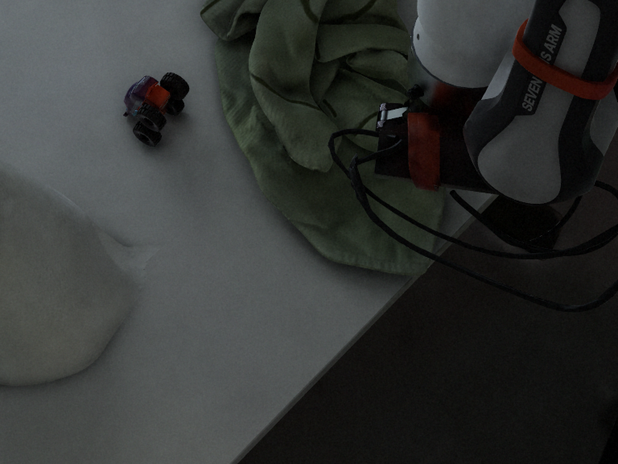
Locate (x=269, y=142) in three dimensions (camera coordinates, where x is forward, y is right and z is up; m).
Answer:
(1.272, -0.038, 0.085)

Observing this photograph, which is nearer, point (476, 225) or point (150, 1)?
point (150, 1)

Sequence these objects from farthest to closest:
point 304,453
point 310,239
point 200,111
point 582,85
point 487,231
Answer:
1. point 487,231
2. point 304,453
3. point 200,111
4. point 310,239
5. point 582,85

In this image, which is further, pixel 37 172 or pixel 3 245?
pixel 37 172

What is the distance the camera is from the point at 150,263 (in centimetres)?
124.8

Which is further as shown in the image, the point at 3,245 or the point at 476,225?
the point at 476,225

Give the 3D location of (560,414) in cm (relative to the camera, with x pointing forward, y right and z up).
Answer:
(195.3, 36.6, -26.5)

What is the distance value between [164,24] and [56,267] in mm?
336

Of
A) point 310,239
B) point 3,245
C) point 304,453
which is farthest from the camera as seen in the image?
point 304,453

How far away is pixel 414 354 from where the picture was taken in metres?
1.996

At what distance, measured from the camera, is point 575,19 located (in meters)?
0.813

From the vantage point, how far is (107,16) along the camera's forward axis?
1368 mm

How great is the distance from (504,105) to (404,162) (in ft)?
0.583

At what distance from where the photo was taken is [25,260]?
1096mm

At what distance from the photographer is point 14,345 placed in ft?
3.791

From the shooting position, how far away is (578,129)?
886mm

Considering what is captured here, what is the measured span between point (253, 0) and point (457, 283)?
84.4 cm

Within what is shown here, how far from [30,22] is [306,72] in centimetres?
30.5

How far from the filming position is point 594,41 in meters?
0.820

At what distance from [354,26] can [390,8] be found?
0.045m

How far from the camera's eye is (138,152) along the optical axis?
1299 millimetres

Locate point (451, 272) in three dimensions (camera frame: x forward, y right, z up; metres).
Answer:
(2.052, 0.217, -0.062)

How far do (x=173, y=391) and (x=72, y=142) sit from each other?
27.5cm
